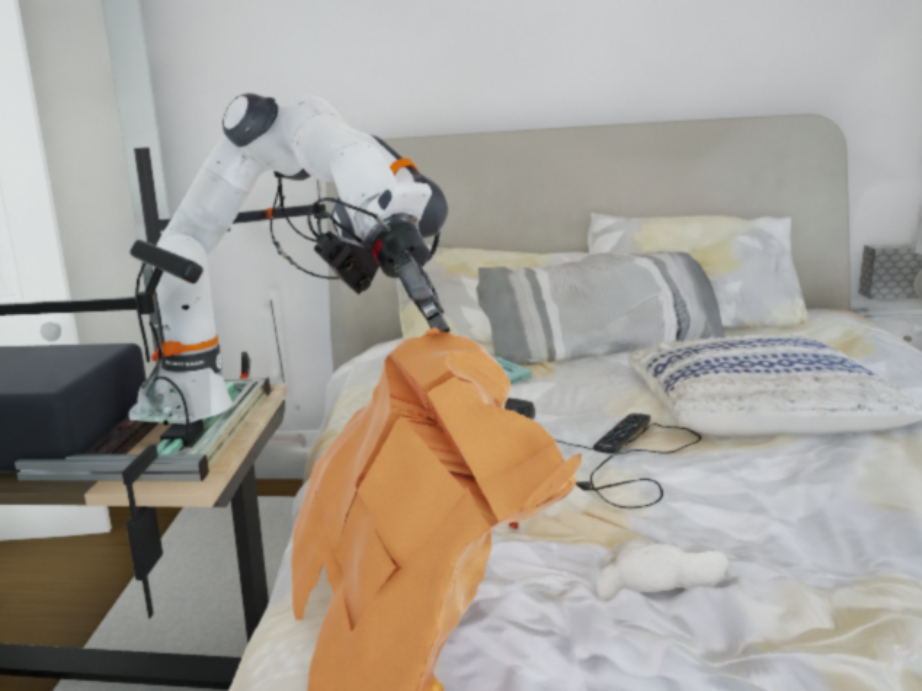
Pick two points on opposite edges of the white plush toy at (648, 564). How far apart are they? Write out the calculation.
Actual span ≈ 17.6 cm
Edge pixels: (600, 571), (725, 555)
Span in the image = sqrt((725 - 600)^2 + (571 - 555)^2) = 126 px
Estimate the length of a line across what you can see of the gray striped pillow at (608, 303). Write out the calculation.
Actual span ≈ 67.0 cm
Edge pixels: (488, 318), (713, 290)
Span in the image = sqrt((713 - 488)^2 + (318 - 290)^2) = 227 px
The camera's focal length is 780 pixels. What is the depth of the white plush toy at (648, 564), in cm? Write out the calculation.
Depth = focal length * actual span / span in the image = 780 * 17.6 / 126 = 109.0 cm
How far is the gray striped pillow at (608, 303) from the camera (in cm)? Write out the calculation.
Depth = focal length * actual span / span in the image = 780 * 67.0 / 227 = 230.2 cm
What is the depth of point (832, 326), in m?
2.257
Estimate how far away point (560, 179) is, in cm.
260.0
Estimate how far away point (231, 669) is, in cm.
193.8
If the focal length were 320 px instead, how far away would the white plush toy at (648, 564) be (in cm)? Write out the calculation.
Depth = focal length * actual span / span in the image = 320 * 17.6 / 126 = 44.7 cm
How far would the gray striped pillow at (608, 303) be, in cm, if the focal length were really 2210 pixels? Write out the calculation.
Depth = focal length * actual span / span in the image = 2210 * 67.0 / 227 = 652.3 cm
